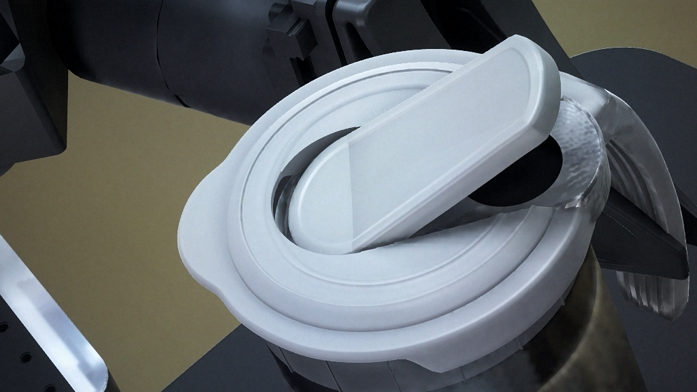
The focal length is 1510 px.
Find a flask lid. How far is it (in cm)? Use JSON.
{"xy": [373, 235], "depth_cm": 31.3}
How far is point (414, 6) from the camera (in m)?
0.393
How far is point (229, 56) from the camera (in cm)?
43.7
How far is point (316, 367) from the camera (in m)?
0.318
